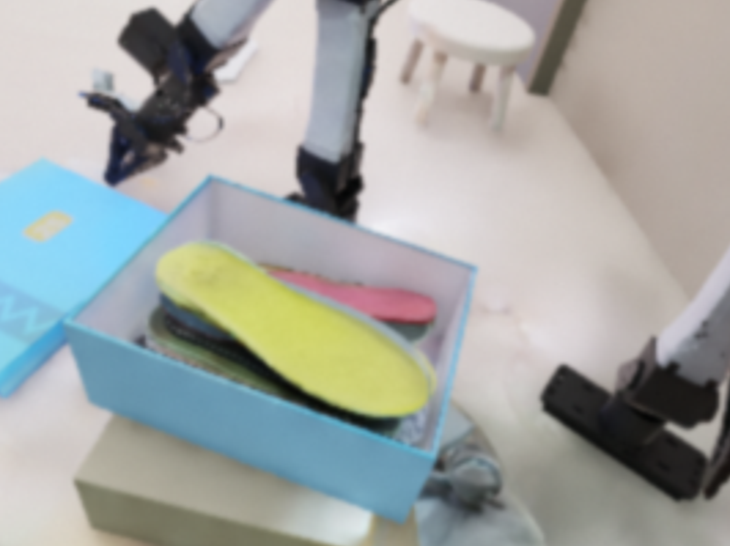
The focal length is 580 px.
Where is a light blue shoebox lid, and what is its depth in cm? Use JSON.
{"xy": [28, 242], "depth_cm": 69.8}
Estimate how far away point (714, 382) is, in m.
0.564
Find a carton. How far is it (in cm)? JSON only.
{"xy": [322, 539], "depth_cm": 46.0}
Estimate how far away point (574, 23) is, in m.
1.275
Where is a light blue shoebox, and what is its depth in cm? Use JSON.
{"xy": [174, 404], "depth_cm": 46.0}
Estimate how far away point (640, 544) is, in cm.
61.8
